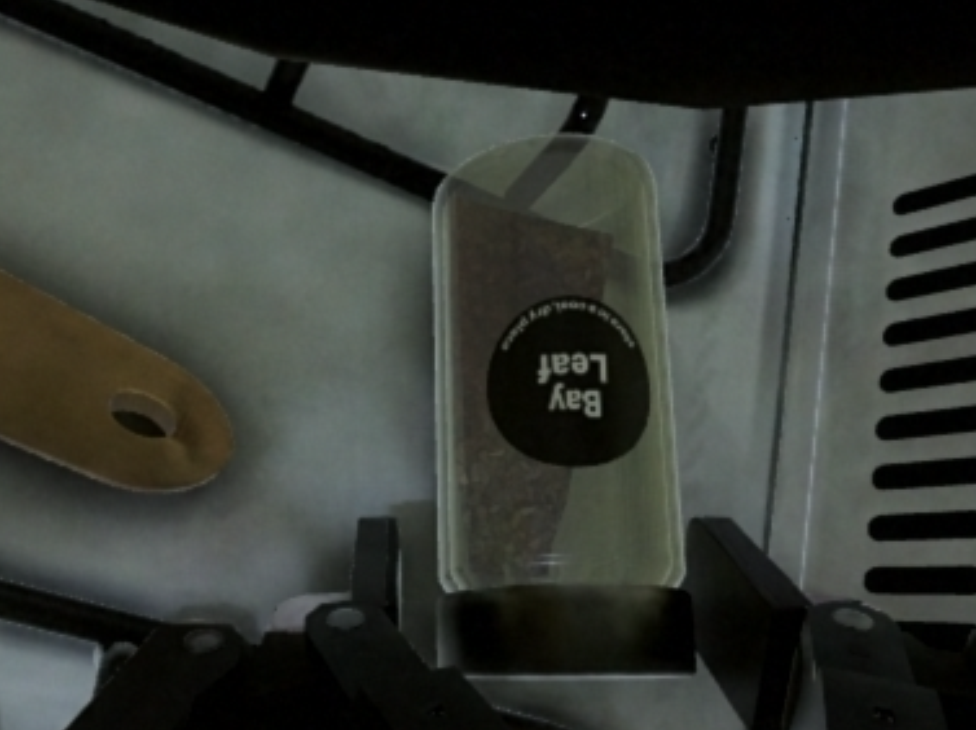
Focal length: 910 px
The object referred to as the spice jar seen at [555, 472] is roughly 0.08m long.
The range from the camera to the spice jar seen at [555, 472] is 0.14m.
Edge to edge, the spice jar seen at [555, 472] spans 0.04m.
